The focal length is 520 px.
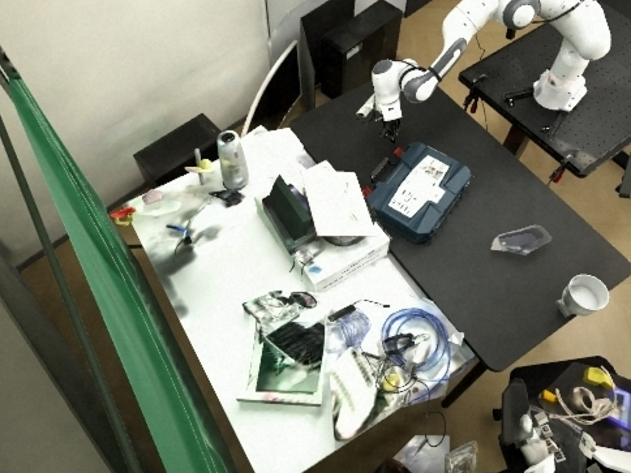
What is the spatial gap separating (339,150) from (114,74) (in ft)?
3.565

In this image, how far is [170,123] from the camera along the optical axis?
2.749 m

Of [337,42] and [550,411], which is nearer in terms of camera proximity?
[550,411]

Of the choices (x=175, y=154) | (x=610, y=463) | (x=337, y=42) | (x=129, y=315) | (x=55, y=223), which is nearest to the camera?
(x=129, y=315)

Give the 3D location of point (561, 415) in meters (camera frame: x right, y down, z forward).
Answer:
(0.869, 0.631, 1.845)

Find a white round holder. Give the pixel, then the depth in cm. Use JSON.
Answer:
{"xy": [582, 289], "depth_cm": 173.8}

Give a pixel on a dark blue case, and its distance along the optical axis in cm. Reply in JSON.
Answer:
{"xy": [408, 196], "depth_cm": 191.9}

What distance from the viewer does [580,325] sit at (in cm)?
253.0

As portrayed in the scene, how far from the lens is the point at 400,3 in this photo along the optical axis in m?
3.534

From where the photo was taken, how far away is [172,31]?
2371mm

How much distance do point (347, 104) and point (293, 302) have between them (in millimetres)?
977

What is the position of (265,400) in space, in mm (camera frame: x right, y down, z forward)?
(-153, 500, 1582)

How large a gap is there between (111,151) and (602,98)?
2.285 metres

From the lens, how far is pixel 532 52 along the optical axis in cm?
229.8

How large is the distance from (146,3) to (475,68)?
144.8cm

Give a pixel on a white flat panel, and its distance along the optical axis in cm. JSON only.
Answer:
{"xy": [326, 188], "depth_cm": 182.7}

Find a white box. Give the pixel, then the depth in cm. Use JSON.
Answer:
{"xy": [339, 261], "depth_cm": 178.7}

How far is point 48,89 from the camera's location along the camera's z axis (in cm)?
212.7

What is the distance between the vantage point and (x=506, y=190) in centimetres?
203.5

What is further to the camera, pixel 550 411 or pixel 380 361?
pixel 550 411

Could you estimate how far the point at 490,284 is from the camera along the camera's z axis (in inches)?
72.30
